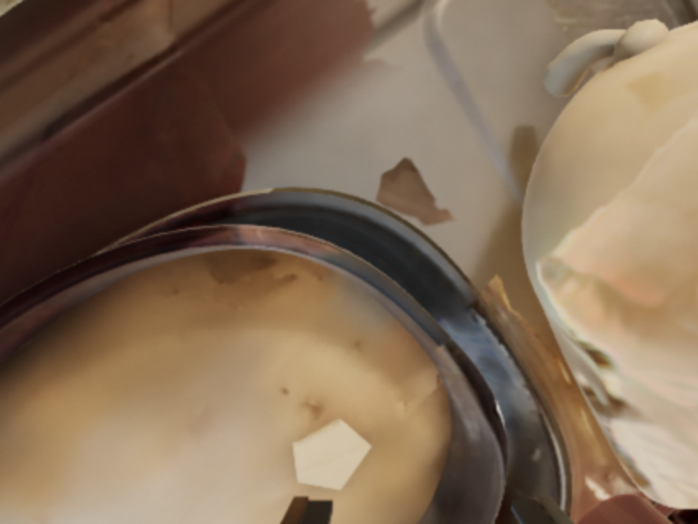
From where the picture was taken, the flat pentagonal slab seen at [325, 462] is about 21.7 centimetres away.
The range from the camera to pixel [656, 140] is 12.5 centimetres.
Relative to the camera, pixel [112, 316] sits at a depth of 20.6 centimetres.
